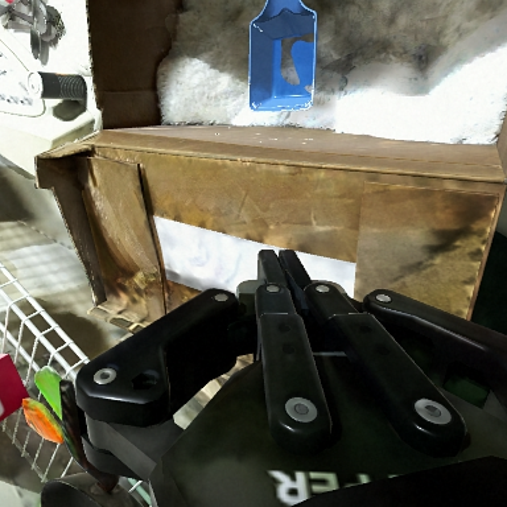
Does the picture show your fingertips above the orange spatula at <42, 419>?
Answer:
Yes.
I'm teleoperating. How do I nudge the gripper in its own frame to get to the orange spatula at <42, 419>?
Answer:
218 millimetres to the left, 266 millimetres down and 158 millimetres forward.
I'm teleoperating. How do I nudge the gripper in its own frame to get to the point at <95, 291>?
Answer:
139 millimetres to the left, 100 millimetres down and 159 millimetres forward.
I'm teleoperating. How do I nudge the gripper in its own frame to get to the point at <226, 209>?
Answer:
18 millimetres to the left, 7 millimetres up and 75 millimetres forward.
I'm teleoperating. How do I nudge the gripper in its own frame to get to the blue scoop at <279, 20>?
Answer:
34 millimetres to the right, 138 millimetres up and 233 millimetres forward.
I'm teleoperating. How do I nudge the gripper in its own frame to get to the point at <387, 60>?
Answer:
129 millimetres to the right, 105 millimetres up and 215 millimetres forward.
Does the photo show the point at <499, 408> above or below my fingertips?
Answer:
Below.
